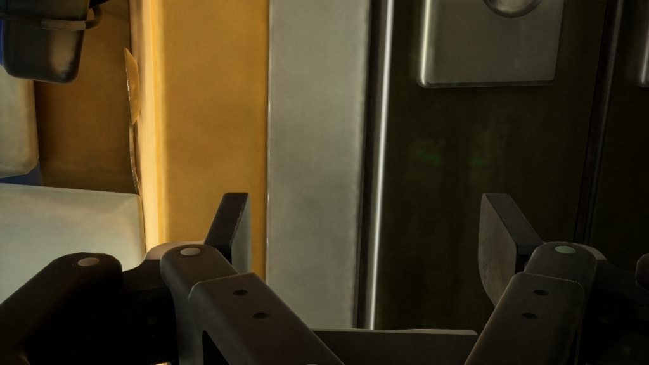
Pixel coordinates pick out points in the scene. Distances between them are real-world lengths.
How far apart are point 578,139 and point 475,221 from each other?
5.0 centimetres

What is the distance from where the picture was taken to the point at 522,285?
0.412ft

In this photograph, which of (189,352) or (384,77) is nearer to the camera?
(189,352)

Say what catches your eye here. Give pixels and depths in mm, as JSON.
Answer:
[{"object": "metal spoon", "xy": [134, 86], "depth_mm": 342}]

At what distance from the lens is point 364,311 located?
0.295 m

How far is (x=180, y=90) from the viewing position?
0.813ft

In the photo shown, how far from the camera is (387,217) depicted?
27.6cm

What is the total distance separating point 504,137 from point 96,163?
0.241 meters

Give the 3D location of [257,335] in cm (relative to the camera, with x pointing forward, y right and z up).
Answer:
(10.9, -1.0, -2.2)

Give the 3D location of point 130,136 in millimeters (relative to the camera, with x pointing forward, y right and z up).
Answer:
(371, -94, 22)

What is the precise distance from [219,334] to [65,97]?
327 millimetres

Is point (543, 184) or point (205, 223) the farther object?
point (543, 184)

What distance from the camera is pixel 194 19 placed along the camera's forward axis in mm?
242

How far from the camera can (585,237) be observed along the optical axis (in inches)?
12.06

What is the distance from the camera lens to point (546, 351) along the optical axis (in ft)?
0.346

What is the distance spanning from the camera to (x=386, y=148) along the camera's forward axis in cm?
26.8

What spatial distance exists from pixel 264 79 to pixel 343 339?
147 millimetres

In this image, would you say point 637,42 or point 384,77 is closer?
point 384,77
